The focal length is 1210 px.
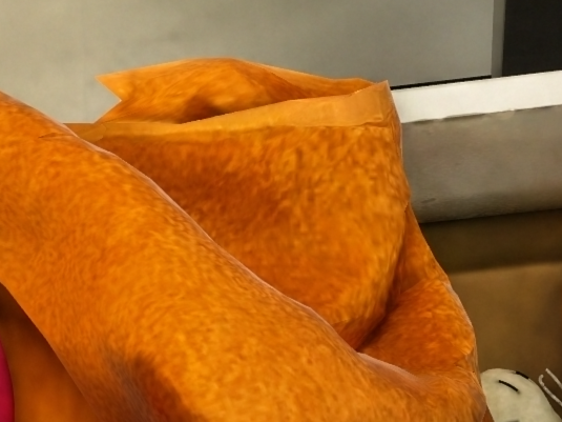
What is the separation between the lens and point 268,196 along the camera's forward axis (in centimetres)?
35.0

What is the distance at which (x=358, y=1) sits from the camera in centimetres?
107.1

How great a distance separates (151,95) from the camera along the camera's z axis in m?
0.370

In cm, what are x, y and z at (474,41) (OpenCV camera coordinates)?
(16.6, -14.5, 103.8)

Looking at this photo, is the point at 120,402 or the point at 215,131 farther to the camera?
the point at 215,131

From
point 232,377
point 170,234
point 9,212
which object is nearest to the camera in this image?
point 232,377

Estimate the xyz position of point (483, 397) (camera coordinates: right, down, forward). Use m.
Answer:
(0.054, 0.049, 0.319)

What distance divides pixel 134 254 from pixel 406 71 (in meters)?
0.762

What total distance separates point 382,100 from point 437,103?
31mm

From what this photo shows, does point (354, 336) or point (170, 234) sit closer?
point (170, 234)

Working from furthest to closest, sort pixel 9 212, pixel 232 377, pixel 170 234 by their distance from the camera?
pixel 9 212, pixel 170 234, pixel 232 377

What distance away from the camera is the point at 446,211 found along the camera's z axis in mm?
425

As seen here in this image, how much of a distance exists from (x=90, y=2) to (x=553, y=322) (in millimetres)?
777

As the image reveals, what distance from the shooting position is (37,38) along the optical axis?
3.596 feet

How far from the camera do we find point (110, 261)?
29.9 centimetres

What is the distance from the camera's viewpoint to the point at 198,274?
0.953 feet

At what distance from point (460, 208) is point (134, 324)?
6.77 inches

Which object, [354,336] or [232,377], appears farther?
[354,336]

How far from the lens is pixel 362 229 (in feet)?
1.140

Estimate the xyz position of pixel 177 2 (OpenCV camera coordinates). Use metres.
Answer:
(-0.094, -0.187, 1.095)

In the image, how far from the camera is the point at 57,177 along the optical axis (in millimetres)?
319

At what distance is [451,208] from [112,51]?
0.703m

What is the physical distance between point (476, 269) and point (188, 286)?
16.4 cm
